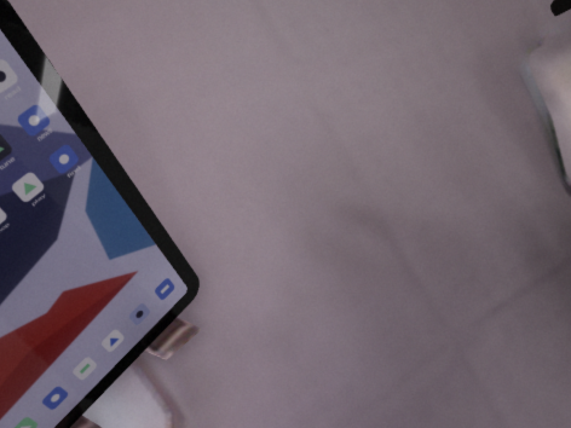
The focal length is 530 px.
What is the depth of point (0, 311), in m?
0.242
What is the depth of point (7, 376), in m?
0.254
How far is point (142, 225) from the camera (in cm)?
28.3
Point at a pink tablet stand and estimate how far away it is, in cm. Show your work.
Pixel: (178, 331)
Opposite edges: (157, 355), (189, 323)
Size in pixels = sqrt((189 - 157)^2 + (355 - 323)^2) = 45 px
True size: about 2.5 cm
Depth = focal length * true size / size in pixels = 530 * 2.5 / 45 = 29.4 cm
